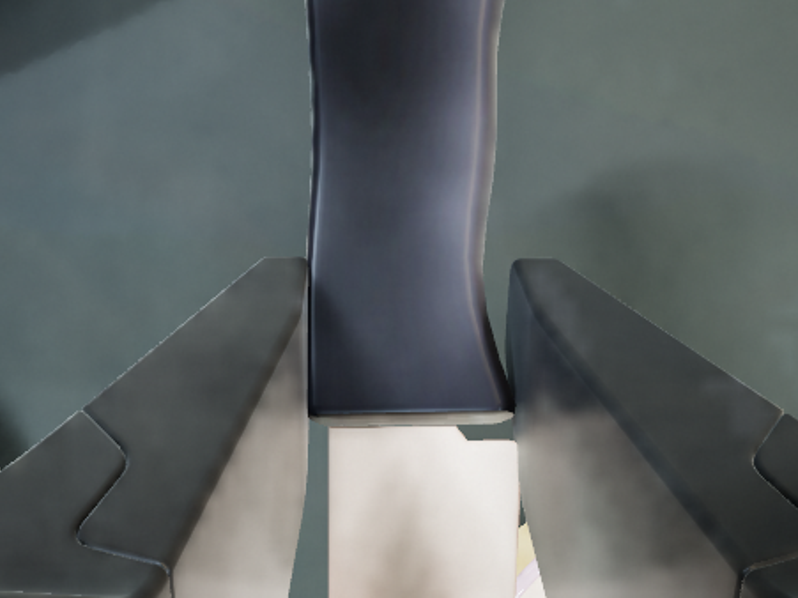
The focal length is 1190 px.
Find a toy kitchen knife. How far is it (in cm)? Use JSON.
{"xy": [384, 107], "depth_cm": 10.6}
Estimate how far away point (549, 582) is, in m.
0.092
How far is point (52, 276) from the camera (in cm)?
17.8
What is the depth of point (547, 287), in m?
0.097
